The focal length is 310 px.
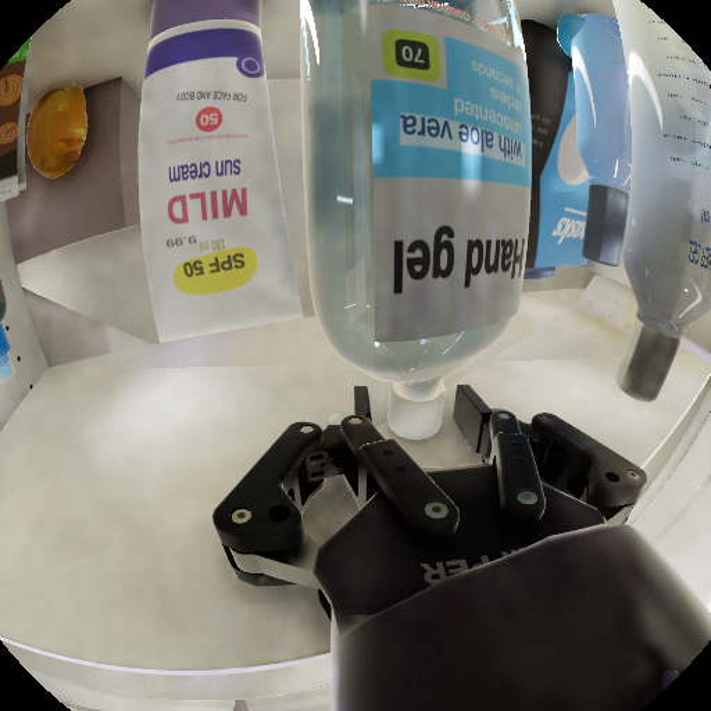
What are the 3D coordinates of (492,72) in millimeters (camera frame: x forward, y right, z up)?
(71, 48, 99)

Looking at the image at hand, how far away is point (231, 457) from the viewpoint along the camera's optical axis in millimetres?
147

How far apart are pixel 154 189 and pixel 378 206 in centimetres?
9.8

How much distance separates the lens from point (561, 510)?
6.8 cm

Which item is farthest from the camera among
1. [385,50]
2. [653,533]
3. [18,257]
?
[653,533]

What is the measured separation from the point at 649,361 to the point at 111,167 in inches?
12.46

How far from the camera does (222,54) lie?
78 mm

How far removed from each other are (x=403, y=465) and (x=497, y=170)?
10.3 centimetres

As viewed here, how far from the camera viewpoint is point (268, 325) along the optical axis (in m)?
0.296

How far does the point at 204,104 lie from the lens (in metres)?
0.088

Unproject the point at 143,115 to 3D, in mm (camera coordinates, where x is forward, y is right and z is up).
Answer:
(85, -91, 103)

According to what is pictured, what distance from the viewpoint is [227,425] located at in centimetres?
16.9

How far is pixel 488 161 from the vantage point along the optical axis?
8.6 centimetres

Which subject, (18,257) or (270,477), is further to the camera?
(18,257)

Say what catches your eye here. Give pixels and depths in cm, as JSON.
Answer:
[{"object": "white tube", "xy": [203, 282], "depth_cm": 13.4}, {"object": "tall bottle", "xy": [453, 77], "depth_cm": 6.8}]

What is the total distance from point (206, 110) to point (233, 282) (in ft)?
0.268

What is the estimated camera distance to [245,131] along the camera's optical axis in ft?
0.336

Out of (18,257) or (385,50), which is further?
(18,257)
